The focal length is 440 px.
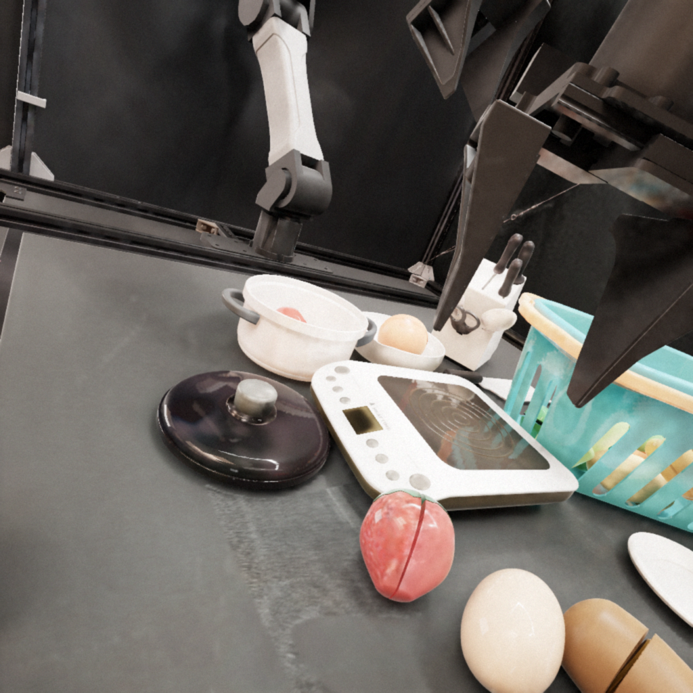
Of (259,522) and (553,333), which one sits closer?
(259,522)

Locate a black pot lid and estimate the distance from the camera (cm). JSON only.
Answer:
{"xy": [269, 432], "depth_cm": 27.2}

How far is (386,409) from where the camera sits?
317 millimetres

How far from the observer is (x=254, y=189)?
79.7 cm

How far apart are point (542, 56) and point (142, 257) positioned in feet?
1.461

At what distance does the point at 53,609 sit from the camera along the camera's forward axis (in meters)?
0.160

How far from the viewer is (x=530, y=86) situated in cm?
24.0

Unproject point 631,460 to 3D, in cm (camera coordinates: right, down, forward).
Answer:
(23.6, 9.5, 36.2)

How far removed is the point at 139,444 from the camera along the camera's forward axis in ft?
0.813

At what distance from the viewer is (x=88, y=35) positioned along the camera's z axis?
55.1 cm

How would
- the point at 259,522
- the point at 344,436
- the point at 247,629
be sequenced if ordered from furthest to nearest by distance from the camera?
1. the point at 344,436
2. the point at 259,522
3. the point at 247,629

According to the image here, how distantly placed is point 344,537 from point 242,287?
1.224ft

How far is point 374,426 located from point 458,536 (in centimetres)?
8.7

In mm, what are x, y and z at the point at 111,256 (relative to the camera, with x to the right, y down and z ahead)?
(-259, -100, 481)

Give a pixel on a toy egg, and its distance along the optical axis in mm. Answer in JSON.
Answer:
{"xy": [520, 659], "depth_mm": 172}

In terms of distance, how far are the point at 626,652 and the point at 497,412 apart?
213 millimetres

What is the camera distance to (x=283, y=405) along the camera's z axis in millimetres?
304

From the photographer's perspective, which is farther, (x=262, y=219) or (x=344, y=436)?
(x=262, y=219)

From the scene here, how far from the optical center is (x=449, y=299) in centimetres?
16.6
